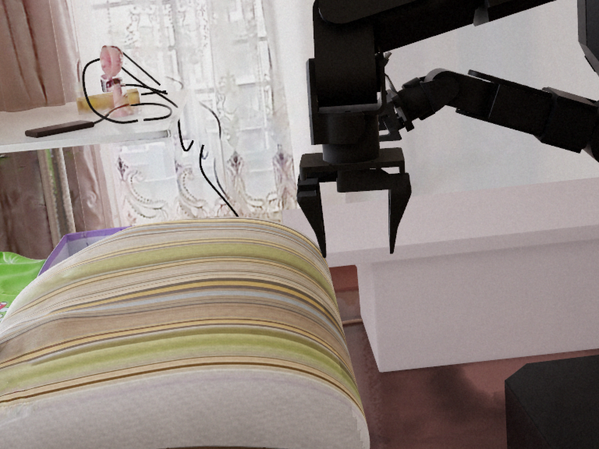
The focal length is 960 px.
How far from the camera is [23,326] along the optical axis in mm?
1088

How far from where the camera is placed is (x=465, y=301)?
8.074 feet

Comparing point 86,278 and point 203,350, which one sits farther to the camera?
point 86,278

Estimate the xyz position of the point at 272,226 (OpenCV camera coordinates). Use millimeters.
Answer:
(-37, 3, 1338)

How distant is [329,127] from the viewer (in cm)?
91.8

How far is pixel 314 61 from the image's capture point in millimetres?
910

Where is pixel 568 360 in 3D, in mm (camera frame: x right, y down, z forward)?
(526, 266, 1884)

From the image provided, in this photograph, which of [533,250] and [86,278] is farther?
[533,250]

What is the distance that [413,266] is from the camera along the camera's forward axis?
2429 millimetres

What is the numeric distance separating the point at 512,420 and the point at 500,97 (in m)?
0.605

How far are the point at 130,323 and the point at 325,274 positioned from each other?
331mm

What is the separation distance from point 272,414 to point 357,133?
0.921ft

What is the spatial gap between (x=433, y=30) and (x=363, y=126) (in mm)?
133

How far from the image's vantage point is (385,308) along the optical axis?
8.053 feet

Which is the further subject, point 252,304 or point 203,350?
point 252,304

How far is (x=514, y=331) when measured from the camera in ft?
8.170

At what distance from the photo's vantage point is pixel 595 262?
245.2 cm
